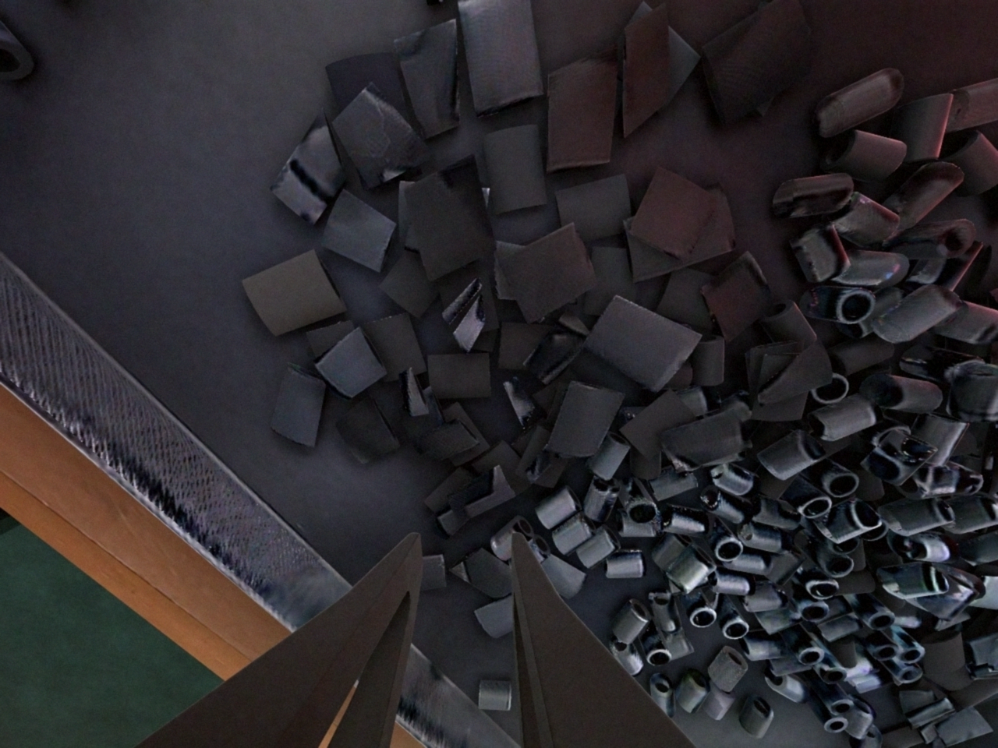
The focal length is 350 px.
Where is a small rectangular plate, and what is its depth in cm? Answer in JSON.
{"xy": [545, 354], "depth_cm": 14.1}
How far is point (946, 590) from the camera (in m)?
0.15
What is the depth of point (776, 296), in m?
0.14
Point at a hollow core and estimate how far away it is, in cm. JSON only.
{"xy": [755, 725], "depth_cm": 20.3}
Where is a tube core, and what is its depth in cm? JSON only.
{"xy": [834, 106], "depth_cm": 12.0}
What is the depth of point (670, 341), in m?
0.13
